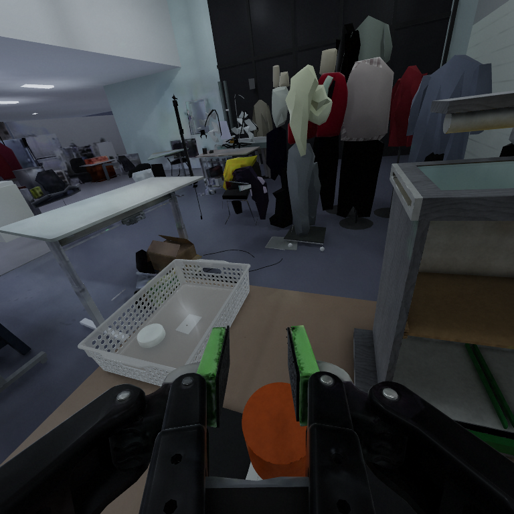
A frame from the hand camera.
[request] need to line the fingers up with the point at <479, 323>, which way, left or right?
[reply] right
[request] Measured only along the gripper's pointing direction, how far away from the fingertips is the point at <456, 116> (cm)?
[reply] 12.2 centimetres
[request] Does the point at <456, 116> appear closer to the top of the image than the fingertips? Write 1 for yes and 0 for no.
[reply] 1
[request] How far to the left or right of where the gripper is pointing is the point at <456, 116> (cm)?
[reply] 17.5 centimetres right
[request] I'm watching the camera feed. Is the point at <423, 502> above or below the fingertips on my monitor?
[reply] below
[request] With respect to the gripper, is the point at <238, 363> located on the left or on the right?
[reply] left
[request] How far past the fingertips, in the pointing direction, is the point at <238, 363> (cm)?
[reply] 27.2 centimetres
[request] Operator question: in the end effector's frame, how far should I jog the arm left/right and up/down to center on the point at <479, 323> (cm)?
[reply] 23.5 centimetres right and 5.2 centimetres down
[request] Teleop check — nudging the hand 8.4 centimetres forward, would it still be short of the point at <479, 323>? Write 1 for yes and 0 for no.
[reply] 1
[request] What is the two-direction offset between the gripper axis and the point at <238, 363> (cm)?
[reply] 3.2 centimetres left and 20.2 centimetres down
